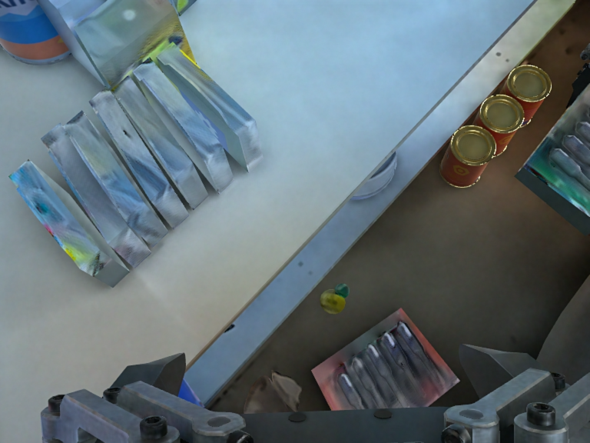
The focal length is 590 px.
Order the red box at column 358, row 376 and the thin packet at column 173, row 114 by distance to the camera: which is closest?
The thin packet
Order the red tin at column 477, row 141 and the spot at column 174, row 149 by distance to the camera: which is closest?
The spot at column 174, row 149
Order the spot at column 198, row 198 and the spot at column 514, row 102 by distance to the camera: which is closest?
The spot at column 198, row 198
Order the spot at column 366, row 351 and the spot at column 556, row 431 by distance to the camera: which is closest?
The spot at column 556, row 431
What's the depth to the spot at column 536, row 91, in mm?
748 millimeters
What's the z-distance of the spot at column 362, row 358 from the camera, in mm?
660 millimeters
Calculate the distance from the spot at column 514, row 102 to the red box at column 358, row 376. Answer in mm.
393 millimeters
